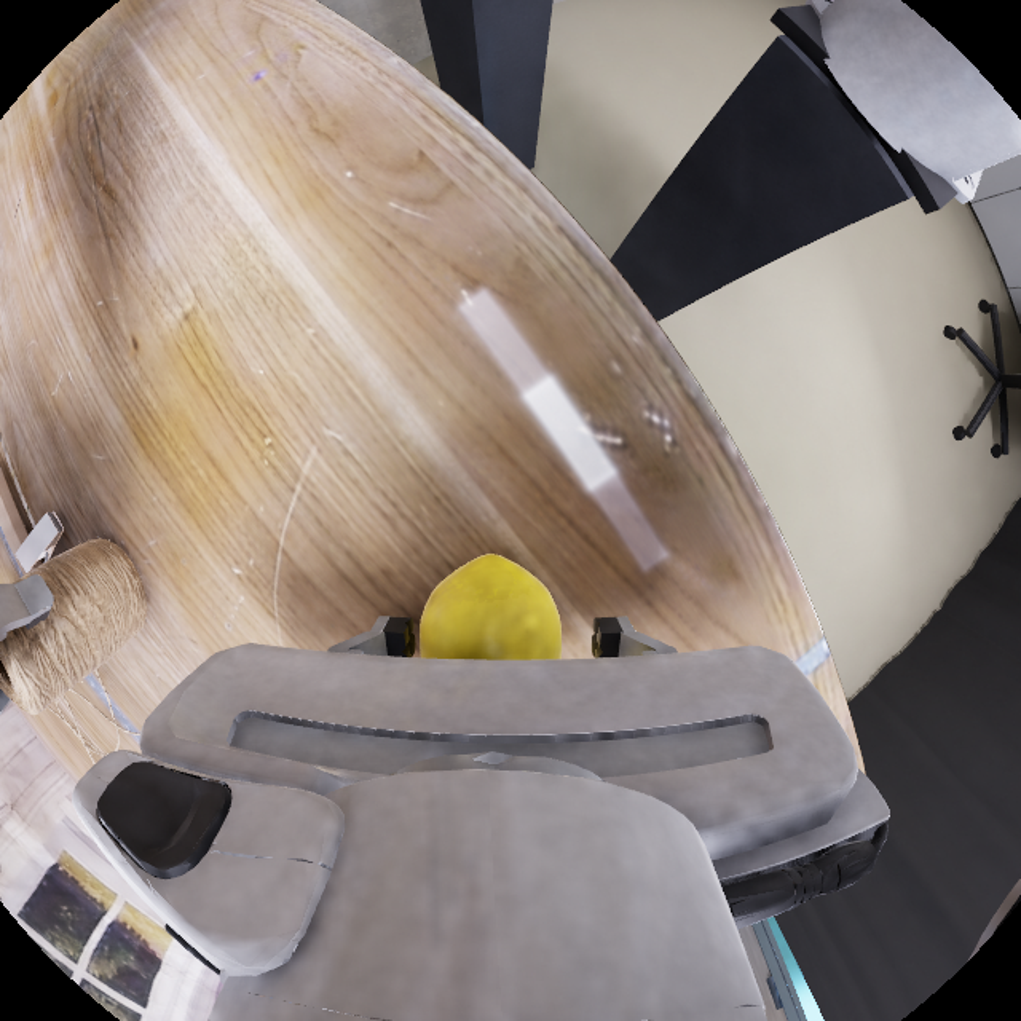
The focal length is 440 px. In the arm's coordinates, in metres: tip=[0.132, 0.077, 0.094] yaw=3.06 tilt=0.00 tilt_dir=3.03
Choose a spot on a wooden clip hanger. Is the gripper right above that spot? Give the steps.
Wooden clip hanger: pixel (18, 538)
Going straight down, the gripper lands at: (503, 611)
Error right in the picture ≈ -0.377 m
Error up in the picture ≈ 0.029 m
Picture right, in the arm's axes = (cos(yaw), sin(yaw)) = (cos(3.06), sin(3.06)) = (-0.997, 0.082)
Picture up, in the arm's axes = (-sin(yaw), cos(yaw)) = (-0.082, -0.997)
Move = error right × picture right + error up × picture up = -0.377 × (-0.997, 0.082) + 0.029 × (-0.082, -0.997) = (0.373, -0.060) m
New position = tip + move = (0.132, 0.077) + (0.373, -0.060) = (0.505, 0.017) m
Distance to move = √(0.373² + (-0.060)²) = 0.378 m
Lined up (within 0.02 m)? 0.378 ≥ 0.02, so no
